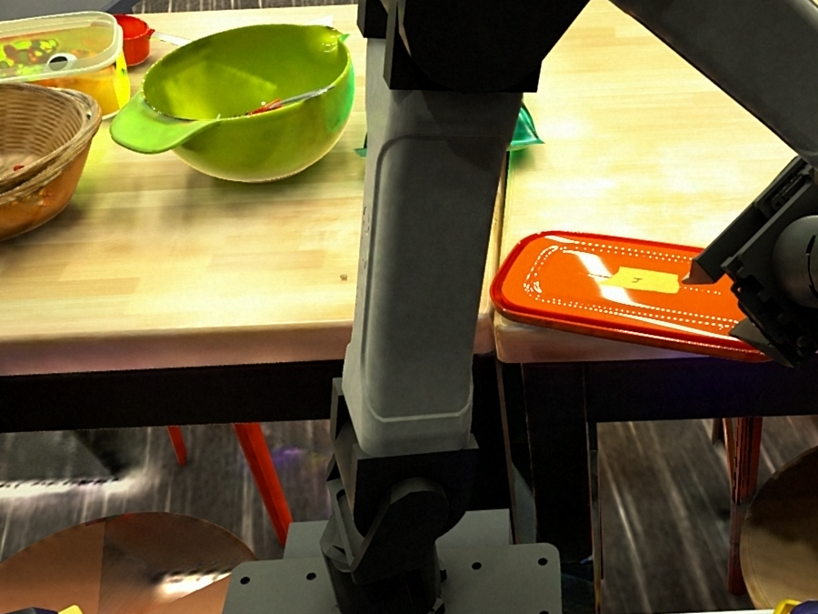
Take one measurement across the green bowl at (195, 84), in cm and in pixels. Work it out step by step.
True span ≈ 19.0 cm
Edge pixels: (126, 102), (353, 102)
Span in the image = 353 − 126 = 227 px
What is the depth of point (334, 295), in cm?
93.4
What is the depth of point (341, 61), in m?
1.09
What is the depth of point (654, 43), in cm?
124.7
